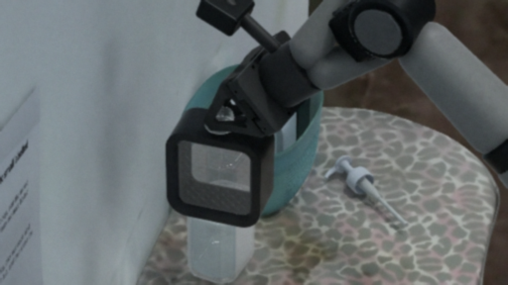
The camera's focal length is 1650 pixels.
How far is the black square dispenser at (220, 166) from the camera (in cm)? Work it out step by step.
Actual size: about 11.4 cm
Edges: (165, 155), (273, 178)
Size in pixels = sqrt((273 - 165)^2 + (178 - 155)^2) = 110 px
Depth = focal length * actual size / size in pixels = 1650 * 11.4 / 110 = 171.0 cm
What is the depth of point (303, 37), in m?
1.533
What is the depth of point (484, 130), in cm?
147.0
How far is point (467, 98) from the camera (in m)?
1.466
